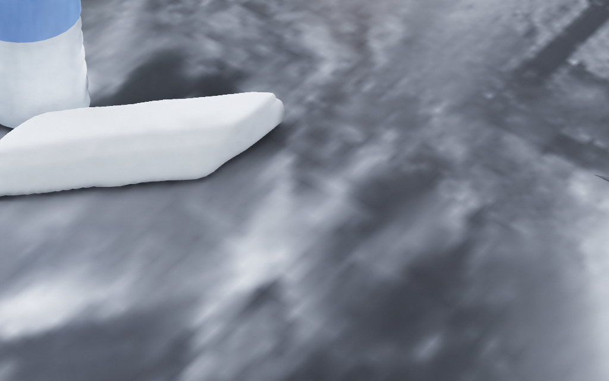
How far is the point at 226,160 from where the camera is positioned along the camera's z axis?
769 mm

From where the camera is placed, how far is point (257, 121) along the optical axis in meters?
0.774

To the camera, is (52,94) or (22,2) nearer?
(22,2)

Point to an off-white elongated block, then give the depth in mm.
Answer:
[118,133], 742 mm

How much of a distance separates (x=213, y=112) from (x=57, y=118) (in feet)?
0.284

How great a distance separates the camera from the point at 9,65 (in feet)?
2.433

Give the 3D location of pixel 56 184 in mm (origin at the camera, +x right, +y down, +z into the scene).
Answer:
(-136, -3, 744)

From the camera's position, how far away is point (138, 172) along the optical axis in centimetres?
75.2

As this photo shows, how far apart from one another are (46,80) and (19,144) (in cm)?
4.2

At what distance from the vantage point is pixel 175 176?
75.7 centimetres

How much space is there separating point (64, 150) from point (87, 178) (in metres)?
0.021

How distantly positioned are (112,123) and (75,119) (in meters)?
0.021

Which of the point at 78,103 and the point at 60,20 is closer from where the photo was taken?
the point at 60,20

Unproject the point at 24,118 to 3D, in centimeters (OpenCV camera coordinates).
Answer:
(-16.0, -4.1, 77.3)

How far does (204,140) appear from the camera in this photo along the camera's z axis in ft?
2.467

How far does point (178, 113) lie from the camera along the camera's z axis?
2.479ft

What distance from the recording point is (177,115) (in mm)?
754
